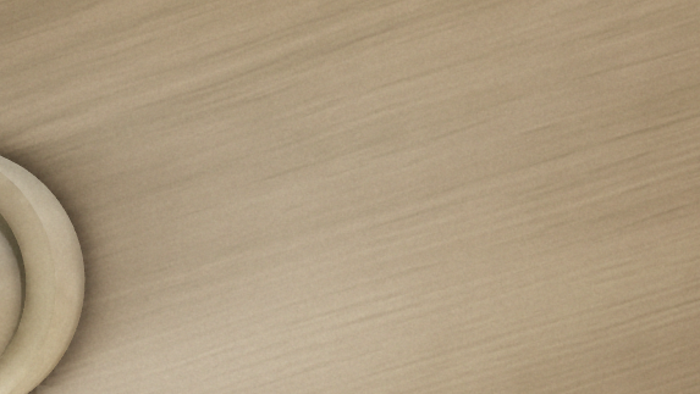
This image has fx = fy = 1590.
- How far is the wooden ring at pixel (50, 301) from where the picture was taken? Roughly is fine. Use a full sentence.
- In camera coordinates, the wooden ring at pixel (50, 301) has a depth of 23 centimetres.
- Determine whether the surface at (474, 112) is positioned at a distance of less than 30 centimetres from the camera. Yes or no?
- Yes.
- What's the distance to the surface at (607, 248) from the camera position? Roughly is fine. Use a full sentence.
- The surface at (607, 248) lies at roughly 24 centimetres from the camera.
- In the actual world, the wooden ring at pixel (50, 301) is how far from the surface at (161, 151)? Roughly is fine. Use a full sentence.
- The distance from the wooden ring at pixel (50, 301) to the surface at (161, 151) is 3 centimetres.
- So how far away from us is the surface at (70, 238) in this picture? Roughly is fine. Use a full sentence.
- From the viewpoint of this photo, the surface at (70, 238) is 24 centimetres away.
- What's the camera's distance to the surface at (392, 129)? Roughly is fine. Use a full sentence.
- From where the picture was taken, the surface at (392, 129) is about 24 centimetres away.
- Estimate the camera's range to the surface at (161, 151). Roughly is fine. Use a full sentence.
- The range from the camera to the surface at (161, 151) is 25 centimetres.
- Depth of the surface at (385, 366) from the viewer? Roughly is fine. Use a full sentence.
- The range from the camera to the surface at (385, 366) is 24 centimetres.
